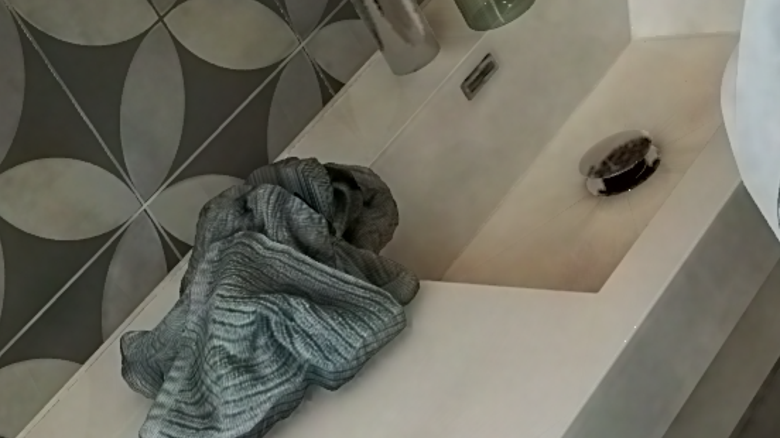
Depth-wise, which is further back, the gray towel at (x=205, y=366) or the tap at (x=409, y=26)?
The tap, by depth.
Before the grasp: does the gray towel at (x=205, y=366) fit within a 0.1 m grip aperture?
No
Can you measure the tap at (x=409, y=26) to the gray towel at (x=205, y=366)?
It's about 0.46 m.
